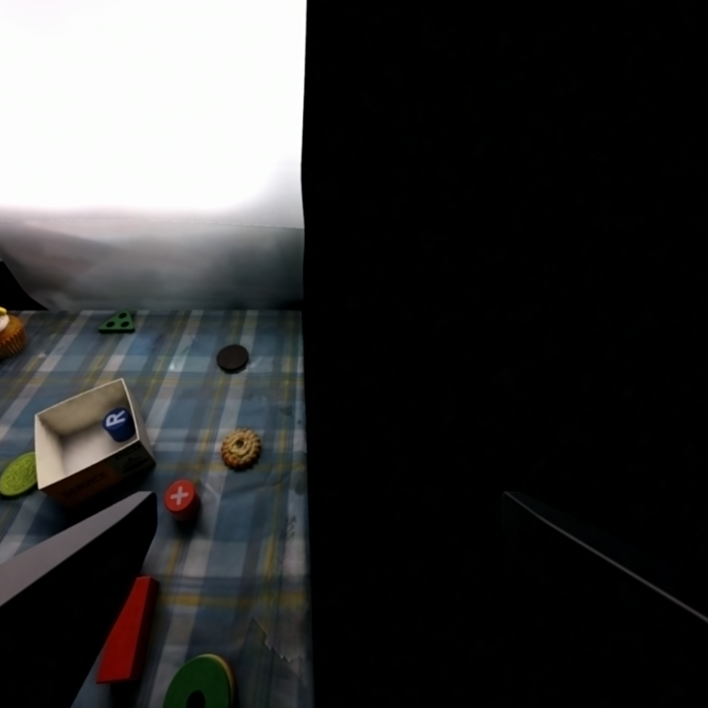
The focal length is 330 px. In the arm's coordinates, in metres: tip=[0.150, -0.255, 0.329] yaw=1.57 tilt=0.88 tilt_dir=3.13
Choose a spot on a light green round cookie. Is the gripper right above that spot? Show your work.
Light green round cookie: at (12, 477)
Spot straight below the gripper: (313, 621)
Error right in the picture ≈ -0.318 m
Error up in the picture ≈ 0.111 m
Picture right, in the arm's axes = (cos(yaw), sin(yaw)) = (cos(1.57), sin(1.57)) = (0.001, 1.000)
Picture up, in the arm's axes = (-sin(yaw), cos(yaw)) = (-1.000, 0.001)
Move = error right * picture right + error up * picture up = -0.318 * (0.001, 1.000) + 0.111 * (-1.000, 0.001) = (-0.111, -0.318) m
New position = tip + move = (0.150, -0.255) + (-0.111, -0.318) = (0.039, -0.573) m
Distance to move = sqrt((-0.111)^2 + (-0.318)^2) = 0.337 m
Lined up (within 0.02 m)? 0.337 >= 0.02, so no
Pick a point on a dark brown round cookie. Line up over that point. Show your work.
Dark brown round cookie: at (231, 358)
Spot straight below the gripper: (313, 621)
Error right in the picture ≈ -0.115 m
Error up in the picture ≈ 0.271 m
Picture right, in the arm's axes = (cos(yaw), sin(yaw)) = (cos(1.57), sin(1.57)) = (0.001, 1.000)
Picture up, in the arm's axes = (-sin(yaw), cos(yaw)) = (-1.000, 0.001)
Move = error right * picture right + error up * picture up = -0.115 * (0.001, 1.000) + 0.271 * (-1.000, 0.001) = (-0.271, -0.115) m
New position = tip + move = (0.150, -0.255) + (-0.271, -0.115) = (-0.121, -0.370) m
Distance to move = sqrt((-0.271)^2 + (-0.115)^2) = 0.294 m
Lined up already (within 0.02 m)? 0.294 >= 0.02, so no
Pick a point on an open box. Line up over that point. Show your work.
Open box: at (97, 465)
Spot straight below the gripper: (313, 621)
Error right in the picture ≈ -0.208 m
Error up in the picture ≈ 0.106 m
Picture right, in the arm's axes = (cos(yaw), sin(yaw)) = (cos(1.57), sin(1.57)) = (0.001, 1.000)
Picture up, in the arm's axes = (-sin(yaw), cos(yaw)) = (-1.000, 0.001)
Move = error right * picture right + error up * picture up = -0.208 * (0.001, 1.000) + 0.106 * (-1.000, 0.001) = (-0.106, -0.208) m
New position = tip + move = (0.150, -0.255) + (-0.106, -0.208) = (0.044, -0.463) m
Distance to move = sqrt((-0.106)^2 + (-0.208)^2) = 0.233 m
Lined up already (within 0.02 m)? 0.233 >= 0.02, so no
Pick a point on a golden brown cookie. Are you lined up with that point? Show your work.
Golden brown cookie: at (237, 450)
Spot straight below the gripper: (313, 621)
Error right in the picture ≈ -0.085 m
Error up in the picture ≈ 0.139 m
Picture right, in the arm's axes = (cos(yaw), sin(yaw)) = (cos(1.57), sin(1.57)) = (0.001, 1.000)
Picture up, in the arm's axes = (-sin(yaw), cos(yaw)) = (-1.000, 0.001)
Move = error right * picture right + error up * picture up = -0.085 * (0.001, 1.000) + 0.139 * (-1.000, 0.001) = (-0.139, -0.085) m
New position = tip + move = (0.150, -0.255) + (-0.139, -0.085) = (0.011, -0.340) m
Distance to move = sqrt((-0.139)^2 + (-0.085)^2) = 0.163 m
Lined up (within 0.02 m)? 0.163 >= 0.02, so no
